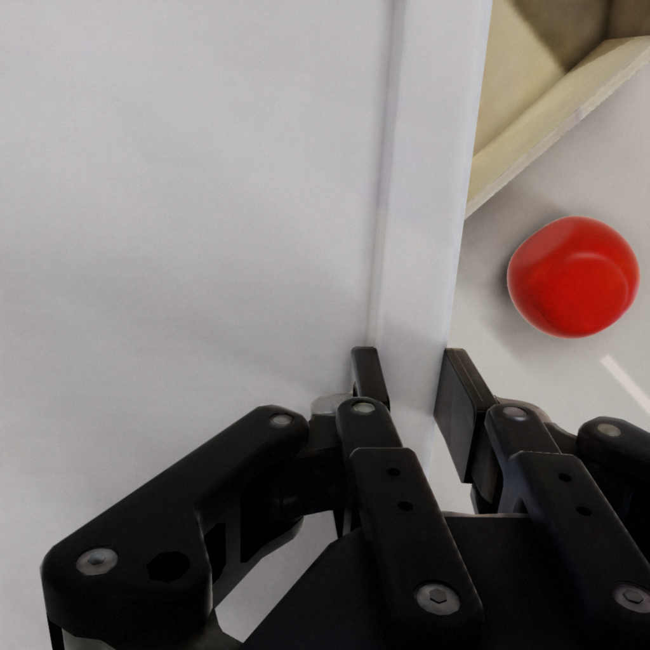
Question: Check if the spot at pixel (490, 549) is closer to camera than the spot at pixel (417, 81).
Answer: yes

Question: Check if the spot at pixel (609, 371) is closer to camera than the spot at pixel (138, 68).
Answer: no

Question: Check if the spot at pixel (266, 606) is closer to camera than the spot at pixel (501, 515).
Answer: no

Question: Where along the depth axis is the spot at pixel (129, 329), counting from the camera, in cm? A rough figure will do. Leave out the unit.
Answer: 17

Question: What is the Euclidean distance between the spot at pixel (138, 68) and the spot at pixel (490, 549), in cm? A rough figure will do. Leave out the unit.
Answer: 14

